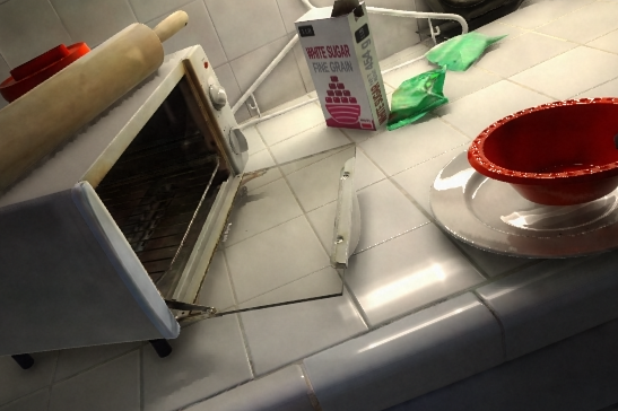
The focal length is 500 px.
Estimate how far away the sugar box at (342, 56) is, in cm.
68.2
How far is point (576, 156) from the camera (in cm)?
46.9
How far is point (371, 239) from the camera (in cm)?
54.0
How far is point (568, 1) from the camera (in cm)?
81.5
